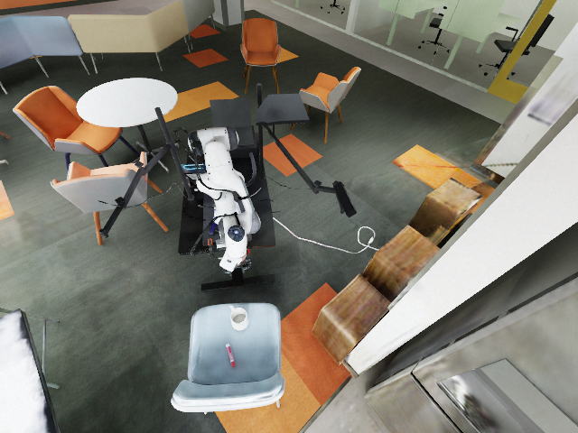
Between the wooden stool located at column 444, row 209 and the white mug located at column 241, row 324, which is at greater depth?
the wooden stool

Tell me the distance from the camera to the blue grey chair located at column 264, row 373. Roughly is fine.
5 feet

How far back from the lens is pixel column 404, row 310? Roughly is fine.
4 feet

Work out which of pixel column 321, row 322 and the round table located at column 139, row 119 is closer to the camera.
pixel column 321, row 322

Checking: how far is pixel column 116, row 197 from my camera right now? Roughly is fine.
7 feet

